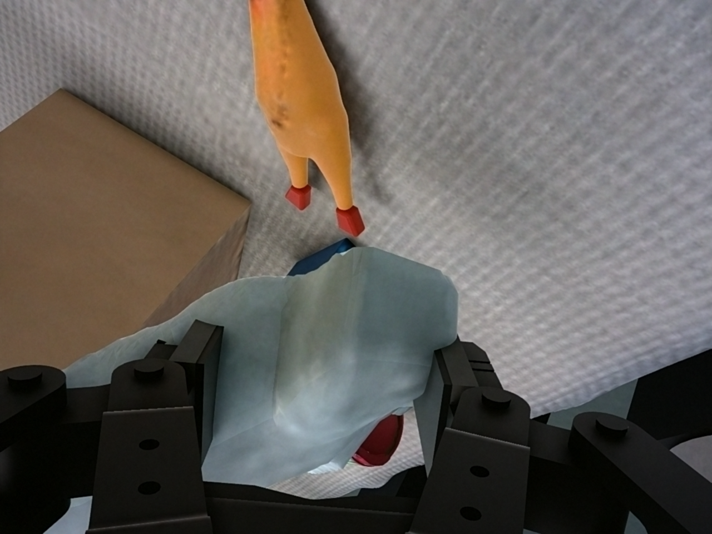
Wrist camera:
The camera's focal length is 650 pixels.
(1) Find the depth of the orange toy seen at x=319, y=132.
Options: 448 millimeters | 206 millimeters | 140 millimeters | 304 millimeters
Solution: 304 millimeters
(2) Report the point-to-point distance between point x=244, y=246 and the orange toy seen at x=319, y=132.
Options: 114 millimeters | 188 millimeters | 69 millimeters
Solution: 188 millimeters
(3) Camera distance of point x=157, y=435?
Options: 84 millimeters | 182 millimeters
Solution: 84 millimeters
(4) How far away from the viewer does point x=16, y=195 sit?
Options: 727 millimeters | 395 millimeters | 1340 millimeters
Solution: 395 millimeters
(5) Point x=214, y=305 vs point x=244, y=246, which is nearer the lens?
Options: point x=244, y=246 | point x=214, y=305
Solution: point x=214, y=305
